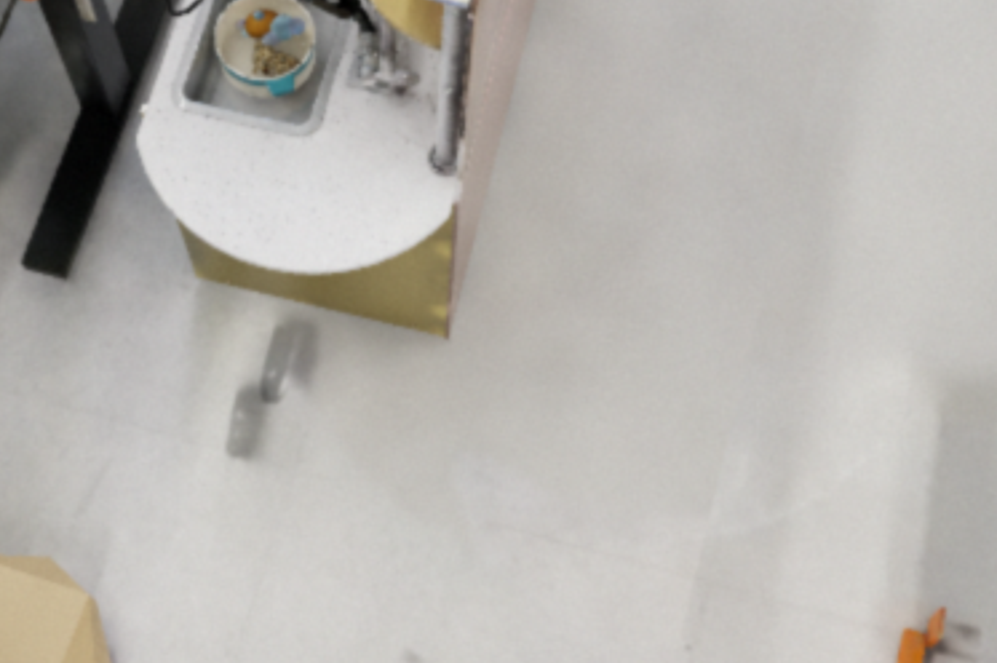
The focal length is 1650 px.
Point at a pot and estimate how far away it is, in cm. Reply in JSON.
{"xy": [225, 44], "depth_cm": 208.4}
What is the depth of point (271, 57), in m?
2.047
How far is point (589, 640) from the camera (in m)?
2.324
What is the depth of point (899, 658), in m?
2.318
